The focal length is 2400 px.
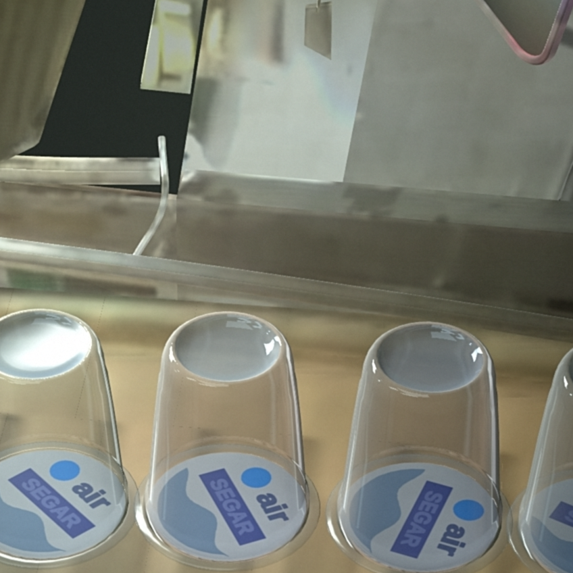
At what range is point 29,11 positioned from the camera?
0.867 m

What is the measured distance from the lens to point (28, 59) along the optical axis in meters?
0.871

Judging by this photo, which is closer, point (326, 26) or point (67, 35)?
point (67, 35)

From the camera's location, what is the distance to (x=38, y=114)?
87.6cm

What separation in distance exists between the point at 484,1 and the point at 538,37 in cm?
3.4

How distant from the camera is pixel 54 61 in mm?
869

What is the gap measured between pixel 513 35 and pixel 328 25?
3.34 inches

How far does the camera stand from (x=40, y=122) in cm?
87.7

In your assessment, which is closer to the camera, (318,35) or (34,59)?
(34,59)

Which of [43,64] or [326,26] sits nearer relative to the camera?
[43,64]

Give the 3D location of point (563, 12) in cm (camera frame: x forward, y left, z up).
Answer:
(89.9, -10.3, 10.2)

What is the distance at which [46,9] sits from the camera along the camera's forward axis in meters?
0.865

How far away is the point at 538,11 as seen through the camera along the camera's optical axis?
91.4cm

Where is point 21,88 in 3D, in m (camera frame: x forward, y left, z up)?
(0.875, 0.097, 0.072)

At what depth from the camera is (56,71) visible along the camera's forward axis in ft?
2.856
